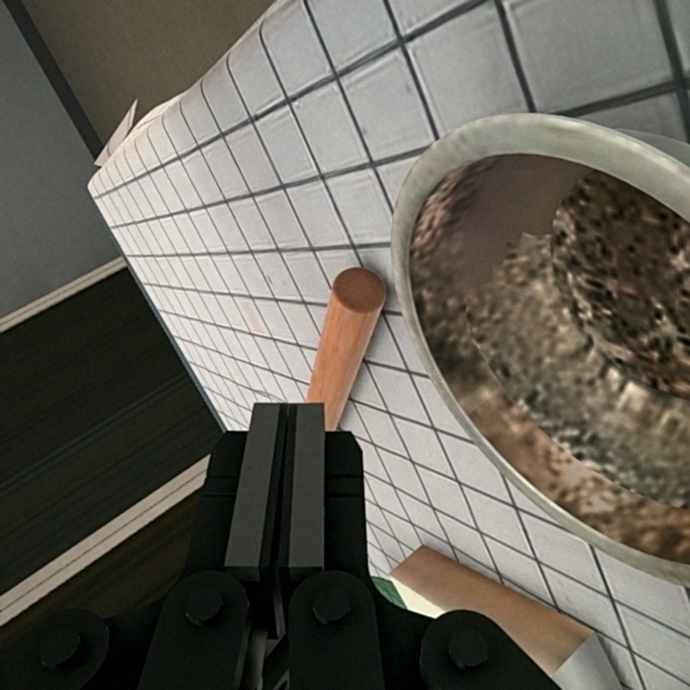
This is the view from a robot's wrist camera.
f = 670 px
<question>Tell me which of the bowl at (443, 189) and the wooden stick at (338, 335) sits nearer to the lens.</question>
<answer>The bowl.</answer>
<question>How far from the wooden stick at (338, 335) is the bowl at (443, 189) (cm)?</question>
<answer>About 17.4 cm.</answer>
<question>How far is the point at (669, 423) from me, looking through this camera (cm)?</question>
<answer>About 20.3 cm.</answer>
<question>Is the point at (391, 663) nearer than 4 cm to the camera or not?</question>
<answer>No.</answer>
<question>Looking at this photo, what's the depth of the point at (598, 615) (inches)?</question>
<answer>About 13.4 in.</answer>
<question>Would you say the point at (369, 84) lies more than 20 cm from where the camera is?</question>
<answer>Yes.</answer>
